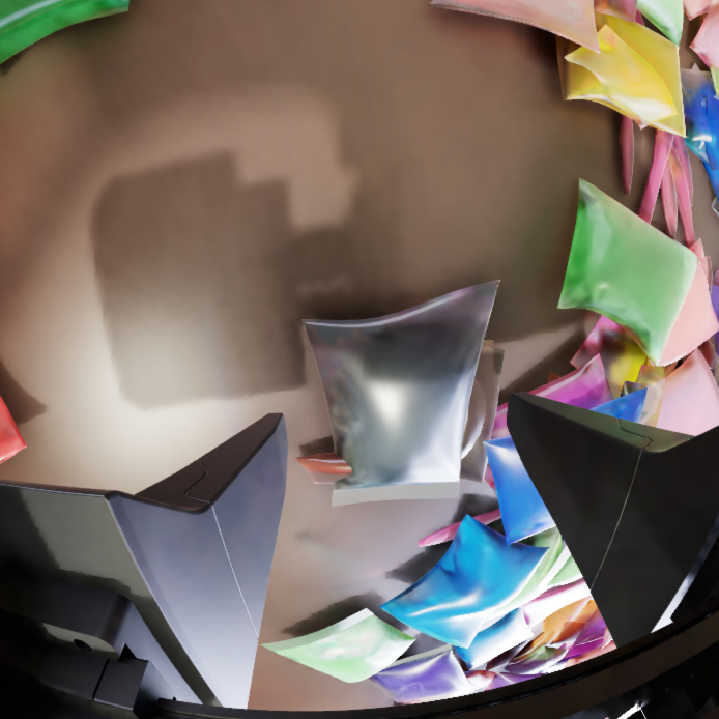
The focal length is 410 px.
Input: What distance is the small purple bag seen at (432, 671) from the camera at?
Output: 17.8 cm
Input: For the grey bag seen at (399, 408) and the small light green bag seen at (344, 655), whose distance to the camera is larger?
Output: The small light green bag
Input: Order the small bright blue bag seen at (461, 578) and pixel (208, 380) by distance to the camera: which is closest?
Output: Pixel (208, 380)
Input: Which has the lower depth value, pixel (392, 353) or pixel (582, 382)?
Output: Pixel (392, 353)
Input: I'm trying to figure out if pixel (540, 297) or pixel (463, 402) is closer to the camera. Which?
Output: Pixel (463, 402)
Input: Distance of the small bright blue bag seen at (461, 578) relative to the small light green bag seen at (344, 655)?
Output: 6.4 cm
Input: How far back from the lens is pixel (586, 38)?
Output: 8.9 cm
Input: Not the pixel distance, the real one: how far is the small purple bag seen at (432, 671) from the grey bag seen at (399, 408)?
Output: 17.5 cm
